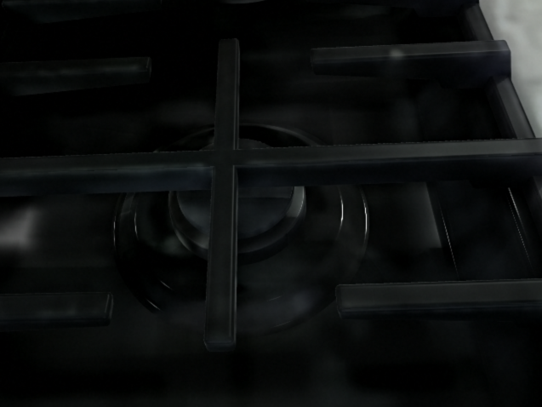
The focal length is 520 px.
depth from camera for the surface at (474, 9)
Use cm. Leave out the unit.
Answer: 28
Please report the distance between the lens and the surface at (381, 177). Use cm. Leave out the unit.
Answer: 21
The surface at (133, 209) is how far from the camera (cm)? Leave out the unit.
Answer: 25
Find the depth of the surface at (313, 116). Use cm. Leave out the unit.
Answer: 29
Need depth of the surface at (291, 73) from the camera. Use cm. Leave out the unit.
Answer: 31
